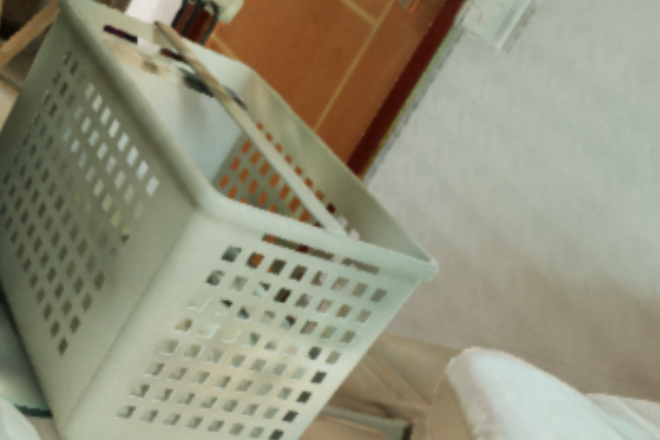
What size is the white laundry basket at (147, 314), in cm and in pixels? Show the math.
Physical size ≈ 47.0 cm
Opposite edges: (2, 125), (329, 395)
Size in the image = √((329 - 2)² + (395 - 125)²) = 424 px
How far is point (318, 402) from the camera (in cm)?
104.4
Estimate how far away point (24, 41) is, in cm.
234.2
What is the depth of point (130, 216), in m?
0.940
